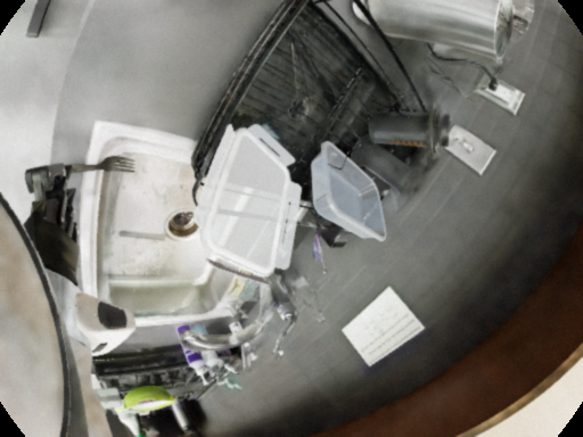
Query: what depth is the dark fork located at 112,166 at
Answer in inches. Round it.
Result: 11 inches.
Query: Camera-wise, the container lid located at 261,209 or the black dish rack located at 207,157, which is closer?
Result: The black dish rack.
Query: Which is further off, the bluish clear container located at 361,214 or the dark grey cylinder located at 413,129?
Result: The bluish clear container.
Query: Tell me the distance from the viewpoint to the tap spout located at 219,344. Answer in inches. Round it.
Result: 15 inches.
